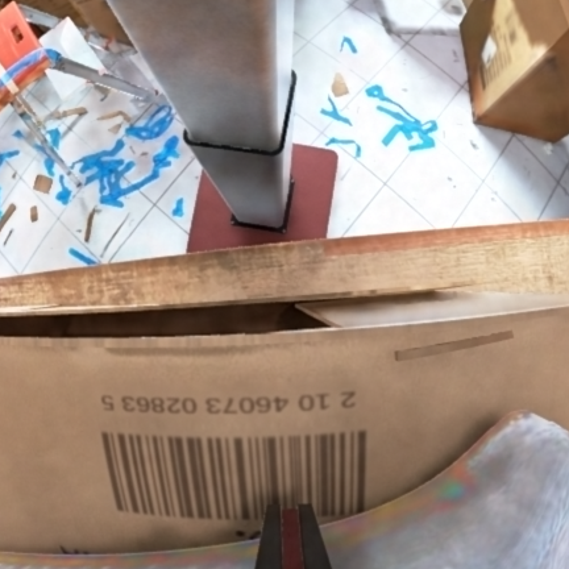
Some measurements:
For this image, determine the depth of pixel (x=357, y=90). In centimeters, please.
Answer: 131.8 centimetres
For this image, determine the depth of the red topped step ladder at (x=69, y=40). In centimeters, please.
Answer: 92.4 centimetres
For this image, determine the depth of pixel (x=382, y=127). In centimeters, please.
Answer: 131.9 centimetres
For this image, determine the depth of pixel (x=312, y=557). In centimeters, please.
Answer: 7.5 centimetres
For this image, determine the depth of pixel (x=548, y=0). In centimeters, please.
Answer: 67.9 centimetres
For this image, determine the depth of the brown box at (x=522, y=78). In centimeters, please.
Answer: 93.1 centimetres
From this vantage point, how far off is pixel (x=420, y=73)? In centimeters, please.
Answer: 132.1 centimetres
